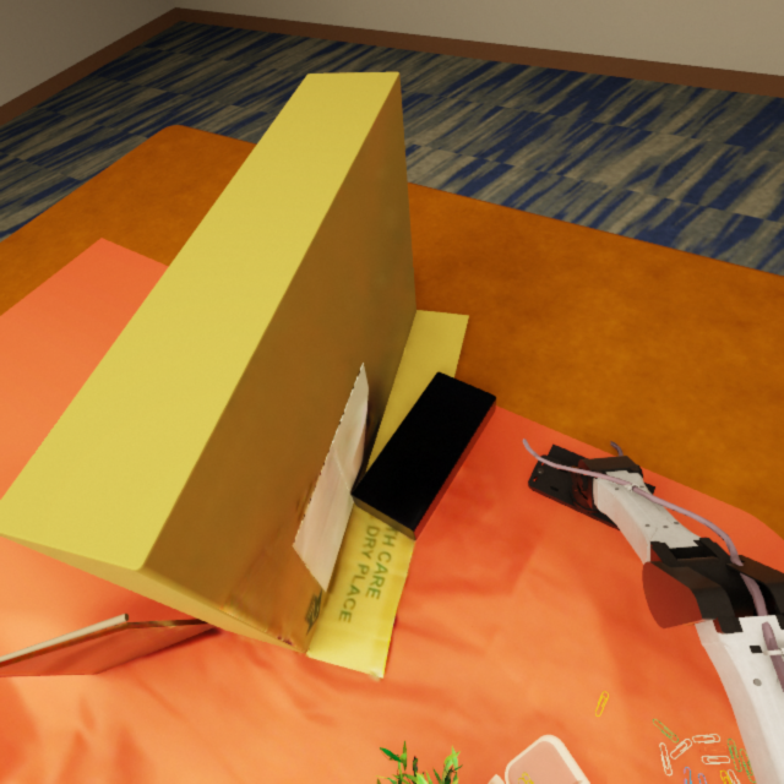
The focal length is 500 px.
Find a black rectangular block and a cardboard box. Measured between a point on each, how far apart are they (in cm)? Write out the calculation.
Black rectangular block: pixel (434, 456), depth ≈ 88.8 cm
Cardboard box: pixel (233, 392), depth ≈ 43.7 cm
Gap in the image plane ≈ 24.1 cm
Depth gap = 88.8 - 43.7 = 45.1 cm
Distance = √(gap in the image plane² + depth gap²) = √(24.1² + 45.1²) = 51.1 cm
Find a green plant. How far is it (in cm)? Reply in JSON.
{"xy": [401, 776], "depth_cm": 57.3}
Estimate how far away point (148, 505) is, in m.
0.38
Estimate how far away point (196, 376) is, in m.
0.45
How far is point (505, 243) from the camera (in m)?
1.28
